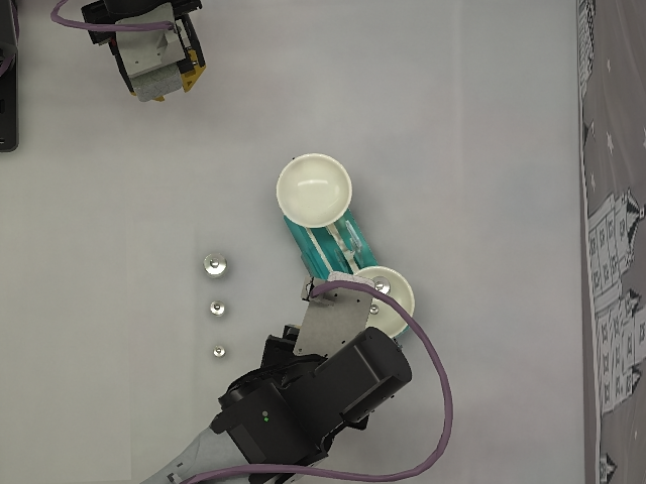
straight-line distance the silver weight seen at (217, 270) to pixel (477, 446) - 0.3 m
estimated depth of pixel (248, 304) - 2.0 m
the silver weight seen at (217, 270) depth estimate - 2.0 m
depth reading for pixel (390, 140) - 2.1 m
